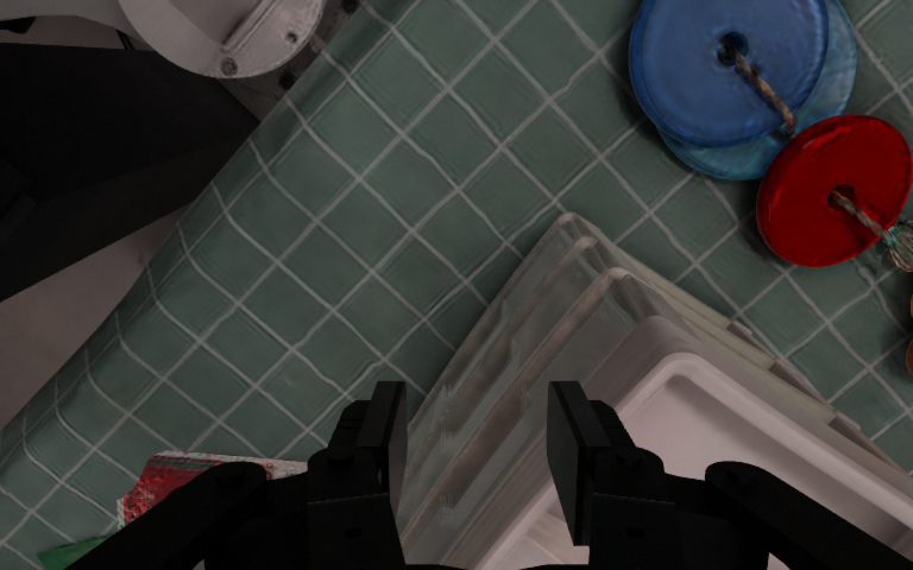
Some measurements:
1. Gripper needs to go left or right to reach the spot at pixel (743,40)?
Right
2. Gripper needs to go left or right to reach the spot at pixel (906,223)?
Right
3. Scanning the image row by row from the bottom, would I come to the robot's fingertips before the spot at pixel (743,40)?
Yes
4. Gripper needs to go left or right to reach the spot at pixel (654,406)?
Right
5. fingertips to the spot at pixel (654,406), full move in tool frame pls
6.9 cm to the right, 3.2 cm down and 8.3 cm forward
